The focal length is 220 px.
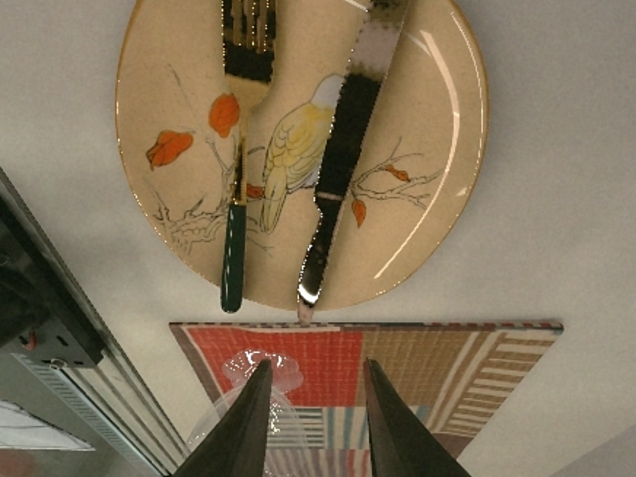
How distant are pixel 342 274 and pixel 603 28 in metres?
0.194

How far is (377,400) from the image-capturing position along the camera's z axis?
81mm

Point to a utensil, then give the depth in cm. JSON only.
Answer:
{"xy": [238, 60], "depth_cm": 11.4}

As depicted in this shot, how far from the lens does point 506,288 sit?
0.652 feet

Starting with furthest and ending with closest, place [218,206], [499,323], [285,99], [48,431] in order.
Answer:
1. [48,431]
2. [499,323]
3. [218,206]
4. [285,99]

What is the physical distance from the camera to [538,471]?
403mm

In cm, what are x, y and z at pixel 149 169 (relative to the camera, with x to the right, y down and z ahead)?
(-10.0, -4.0, 13.3)

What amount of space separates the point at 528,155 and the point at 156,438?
60.6 centimetres

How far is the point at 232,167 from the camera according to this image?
0.472ft

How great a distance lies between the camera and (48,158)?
0.152 meters

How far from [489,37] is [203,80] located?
152mm

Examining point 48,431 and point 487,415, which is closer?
point 487,415

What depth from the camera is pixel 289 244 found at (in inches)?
6.63

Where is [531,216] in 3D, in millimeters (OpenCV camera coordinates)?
(160, -15, 168)

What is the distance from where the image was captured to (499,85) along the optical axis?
0.435 ft

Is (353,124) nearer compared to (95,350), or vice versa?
(353,124)

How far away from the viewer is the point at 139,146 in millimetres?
126

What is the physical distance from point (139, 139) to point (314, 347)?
8.92 inches

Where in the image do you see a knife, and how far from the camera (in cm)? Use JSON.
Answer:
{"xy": [363, 97], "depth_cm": 10.8}
